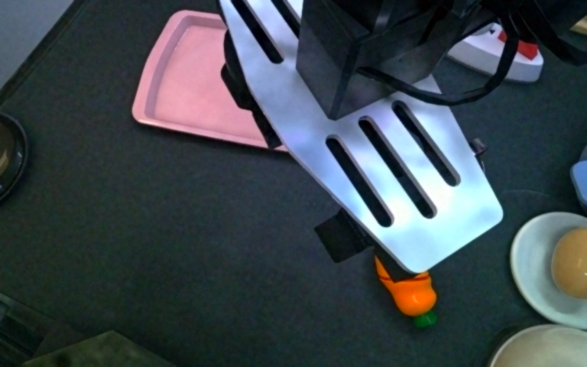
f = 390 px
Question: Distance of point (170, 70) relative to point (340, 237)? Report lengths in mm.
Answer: Roughly 337mm

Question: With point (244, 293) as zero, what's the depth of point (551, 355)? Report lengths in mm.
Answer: Roughly -75mm

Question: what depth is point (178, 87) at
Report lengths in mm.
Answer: Roughly 420mm

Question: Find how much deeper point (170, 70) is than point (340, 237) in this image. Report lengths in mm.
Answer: Roughly 258mm

